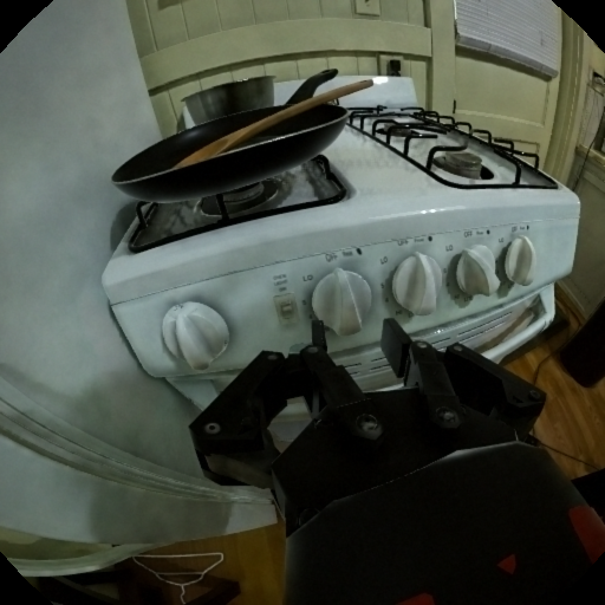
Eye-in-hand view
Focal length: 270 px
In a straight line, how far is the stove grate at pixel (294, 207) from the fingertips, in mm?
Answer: 121mm
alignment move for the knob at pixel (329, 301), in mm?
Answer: Left: 10mm and up: 4mm
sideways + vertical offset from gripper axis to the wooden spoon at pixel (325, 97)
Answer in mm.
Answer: Left: 2mm and up: 228mm
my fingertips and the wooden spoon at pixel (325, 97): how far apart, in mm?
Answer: 288mm
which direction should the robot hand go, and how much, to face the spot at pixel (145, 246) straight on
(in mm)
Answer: Left: 179mm and up: 53mm
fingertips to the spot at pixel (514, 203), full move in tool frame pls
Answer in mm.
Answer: Right: 195mm, up: 105mm and forward: 77mm
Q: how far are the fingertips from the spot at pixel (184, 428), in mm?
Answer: 366mm
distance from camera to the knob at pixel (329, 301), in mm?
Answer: 217mm
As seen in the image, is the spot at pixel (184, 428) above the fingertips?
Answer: No
